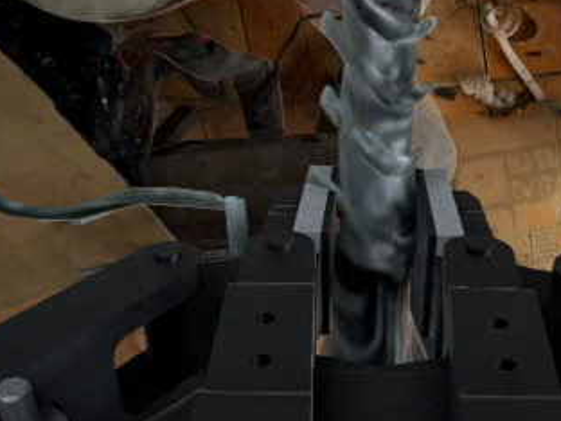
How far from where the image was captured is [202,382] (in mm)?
121

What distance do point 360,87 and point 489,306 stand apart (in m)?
0.058

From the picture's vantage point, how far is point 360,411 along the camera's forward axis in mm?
82

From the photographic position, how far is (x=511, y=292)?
9.4cm

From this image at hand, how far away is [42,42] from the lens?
30.03 inches

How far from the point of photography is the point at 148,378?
0.386 feet

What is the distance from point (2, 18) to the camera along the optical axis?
0.725 metres

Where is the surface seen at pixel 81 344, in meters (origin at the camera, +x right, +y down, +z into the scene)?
(-0.028, 0.019, 0.096)

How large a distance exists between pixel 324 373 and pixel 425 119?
0.831 meters

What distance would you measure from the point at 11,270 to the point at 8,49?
0.984 feet

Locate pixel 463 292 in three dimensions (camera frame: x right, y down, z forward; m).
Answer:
(0.025, 0.011, 0.094)

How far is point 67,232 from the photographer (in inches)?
33.10

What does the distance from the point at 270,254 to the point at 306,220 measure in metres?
0.016

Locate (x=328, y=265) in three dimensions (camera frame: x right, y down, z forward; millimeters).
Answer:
(9, 10, 128)

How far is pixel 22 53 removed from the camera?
748mm

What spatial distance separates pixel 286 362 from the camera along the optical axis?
0.268 ft
